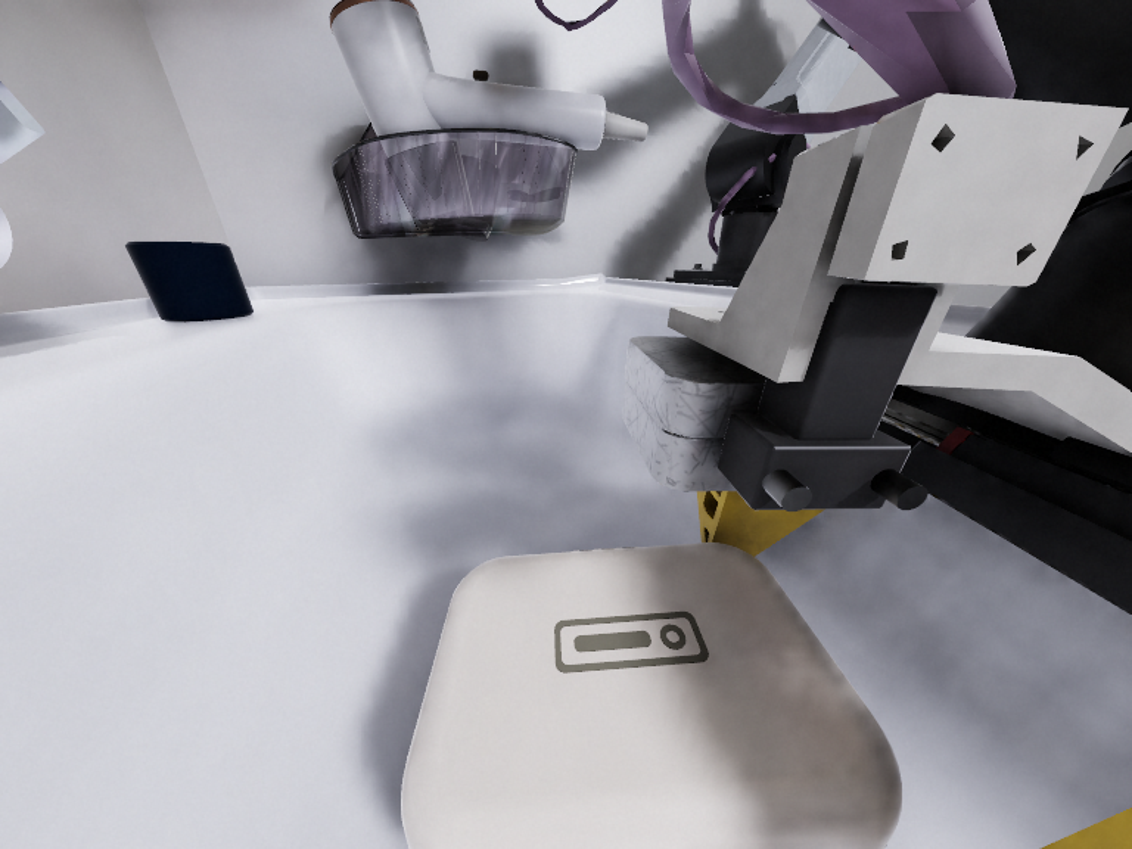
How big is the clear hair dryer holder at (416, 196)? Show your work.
Real size ~ 23.7 cm
Edges: (334, 179), (570, 189)
Apparent size = sqrt((570 - 334)**2 + (189 - 179)**2) = 236 px
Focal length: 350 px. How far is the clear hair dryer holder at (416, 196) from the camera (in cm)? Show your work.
Distance = focal length * real size / apparent size = 350 * 23.7 / 236 = 35.1 cm
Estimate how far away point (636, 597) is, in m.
0.121
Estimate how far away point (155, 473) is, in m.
0.141
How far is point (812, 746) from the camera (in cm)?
8.3
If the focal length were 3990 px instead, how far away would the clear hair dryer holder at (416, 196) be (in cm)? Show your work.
Distance = focal length * real size / apparent size = 3990 * 23.7 / 236 = 400.7 cm
